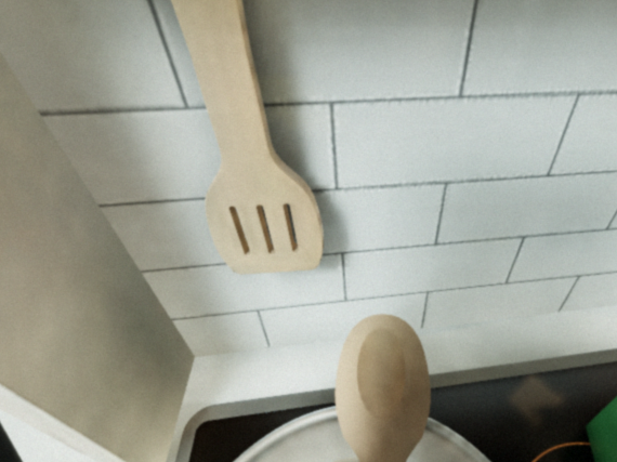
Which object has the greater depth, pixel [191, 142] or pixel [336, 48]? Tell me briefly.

That would be pixel [191, 142].

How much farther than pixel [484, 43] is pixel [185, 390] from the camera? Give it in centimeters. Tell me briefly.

Depth difference is 10.0 cm.

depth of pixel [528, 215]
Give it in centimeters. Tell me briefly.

The depth is 15.6 cm.

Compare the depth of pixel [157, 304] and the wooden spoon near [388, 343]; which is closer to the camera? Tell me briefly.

It looks like the wooden spoon near [388, 343] is nearer.

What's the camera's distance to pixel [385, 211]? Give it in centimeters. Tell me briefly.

It's about 15.8 cm away.

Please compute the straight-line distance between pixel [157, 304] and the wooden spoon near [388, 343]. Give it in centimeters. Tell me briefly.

Just about 12.4 cm.

